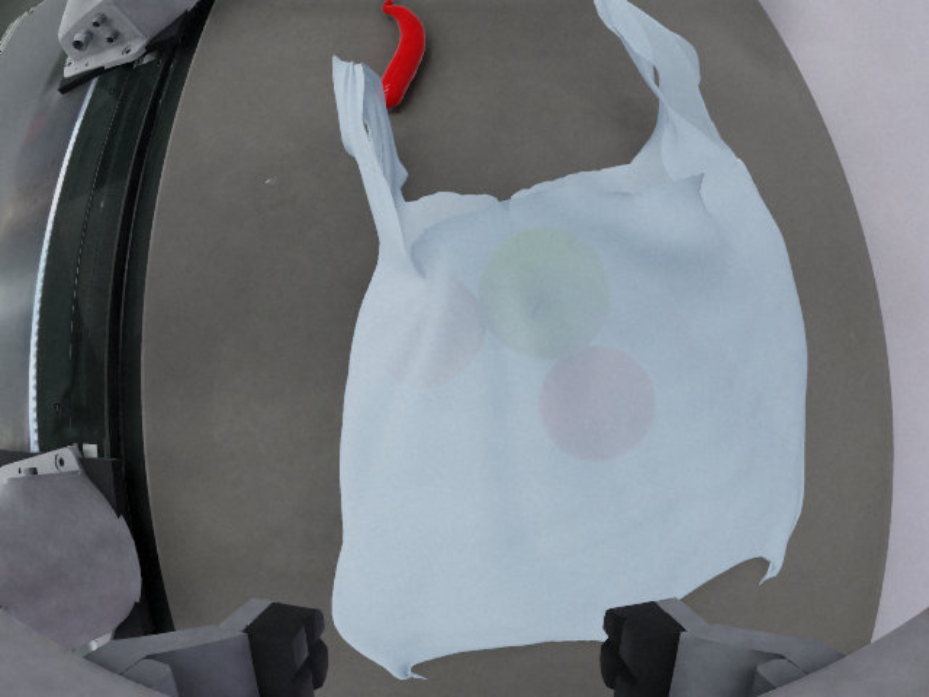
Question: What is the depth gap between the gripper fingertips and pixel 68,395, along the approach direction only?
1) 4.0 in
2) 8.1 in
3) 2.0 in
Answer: 2

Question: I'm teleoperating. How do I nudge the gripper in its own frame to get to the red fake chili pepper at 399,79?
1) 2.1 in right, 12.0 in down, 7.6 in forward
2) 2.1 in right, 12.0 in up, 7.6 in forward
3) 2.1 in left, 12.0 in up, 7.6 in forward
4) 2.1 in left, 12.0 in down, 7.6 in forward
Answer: 3

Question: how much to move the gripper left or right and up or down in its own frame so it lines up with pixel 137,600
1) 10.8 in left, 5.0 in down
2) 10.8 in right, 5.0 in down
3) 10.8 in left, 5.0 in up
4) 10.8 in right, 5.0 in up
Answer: 1

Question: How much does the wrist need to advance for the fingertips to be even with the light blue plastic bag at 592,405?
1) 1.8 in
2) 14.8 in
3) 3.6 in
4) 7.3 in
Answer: 3

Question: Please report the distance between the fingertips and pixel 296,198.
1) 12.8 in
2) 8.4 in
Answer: 1

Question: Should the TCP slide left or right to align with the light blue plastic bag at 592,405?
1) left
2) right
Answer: 2

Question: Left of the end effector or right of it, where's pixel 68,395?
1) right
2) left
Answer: 2

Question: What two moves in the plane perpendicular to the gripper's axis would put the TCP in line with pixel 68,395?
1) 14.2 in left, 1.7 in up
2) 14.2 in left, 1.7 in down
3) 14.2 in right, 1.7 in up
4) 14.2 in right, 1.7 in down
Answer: 1

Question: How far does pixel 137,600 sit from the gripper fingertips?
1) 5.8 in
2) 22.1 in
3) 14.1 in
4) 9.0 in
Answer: 3

